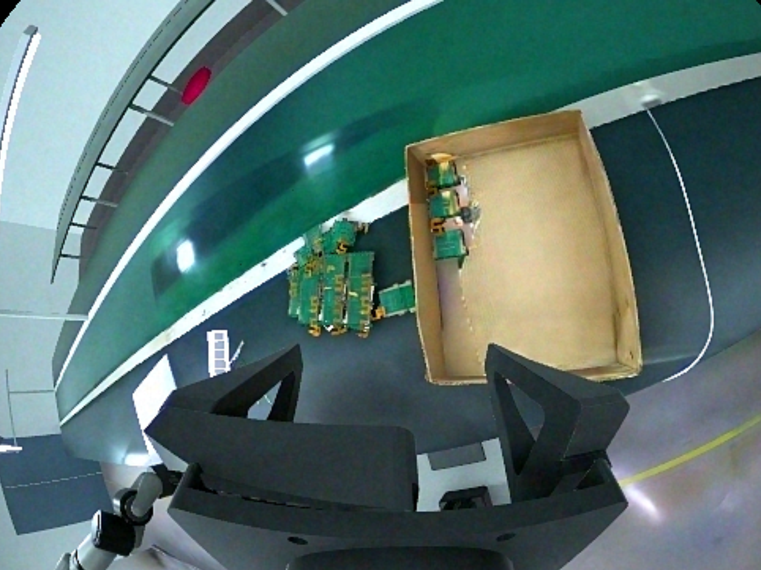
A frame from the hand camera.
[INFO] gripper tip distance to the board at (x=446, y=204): 38.4 cm
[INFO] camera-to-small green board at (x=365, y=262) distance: 55.3 cm
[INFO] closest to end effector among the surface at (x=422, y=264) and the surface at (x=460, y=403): the surface at (x=422, y=264)
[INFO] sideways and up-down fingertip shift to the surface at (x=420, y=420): right: 5.0 cm, down: 31.2 cm
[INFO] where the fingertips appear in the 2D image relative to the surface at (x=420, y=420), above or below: above
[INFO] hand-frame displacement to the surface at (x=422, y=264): right: 4.6 cm, down: 6.9 cm, forward: 31.3 cm
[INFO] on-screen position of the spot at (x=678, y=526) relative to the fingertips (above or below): below
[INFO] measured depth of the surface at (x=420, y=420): 51.2 cm
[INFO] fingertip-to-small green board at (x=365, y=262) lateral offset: left: 4.2 cm
